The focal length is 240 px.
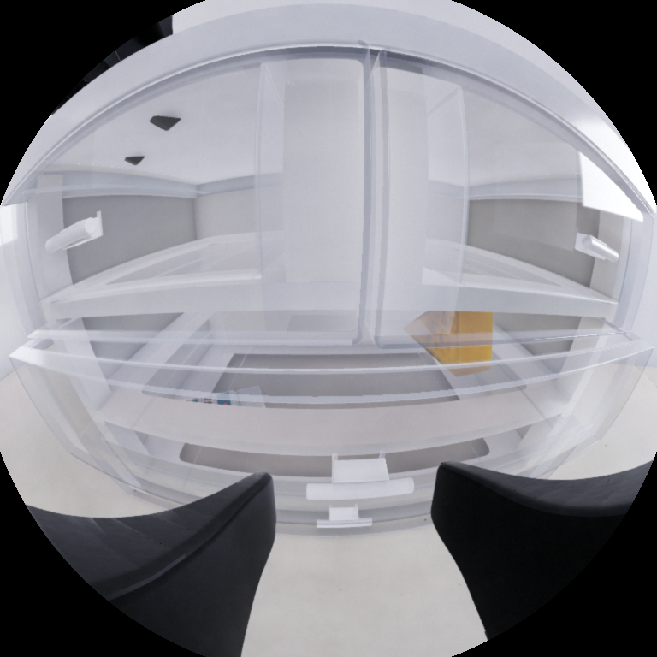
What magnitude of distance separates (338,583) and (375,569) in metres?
0.024

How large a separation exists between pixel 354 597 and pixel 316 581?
0.025 m

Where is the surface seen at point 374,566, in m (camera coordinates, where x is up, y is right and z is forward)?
(-0.146, 0.028, 0.094)

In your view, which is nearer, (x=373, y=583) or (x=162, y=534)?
(x=162, y=534)

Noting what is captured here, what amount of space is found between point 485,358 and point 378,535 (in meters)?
0.137

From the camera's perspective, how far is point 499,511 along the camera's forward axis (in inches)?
1.19

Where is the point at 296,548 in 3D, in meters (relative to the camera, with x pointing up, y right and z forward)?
(-0.140, -0.020, 0.107)

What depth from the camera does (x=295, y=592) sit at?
0.258ft

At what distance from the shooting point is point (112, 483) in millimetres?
117

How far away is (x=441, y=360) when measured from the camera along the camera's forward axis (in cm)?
14.5

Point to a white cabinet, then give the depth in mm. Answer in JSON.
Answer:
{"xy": [230, 203], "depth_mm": 47}

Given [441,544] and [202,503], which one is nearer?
[202,503]

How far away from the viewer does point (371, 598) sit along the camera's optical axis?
0.074m

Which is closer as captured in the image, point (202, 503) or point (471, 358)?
point (202, 503)

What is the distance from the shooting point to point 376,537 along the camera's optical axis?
11.4 cm

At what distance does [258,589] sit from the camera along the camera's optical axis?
77 mm

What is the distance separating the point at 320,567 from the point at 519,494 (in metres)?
0.138

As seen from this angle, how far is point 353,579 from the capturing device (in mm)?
87
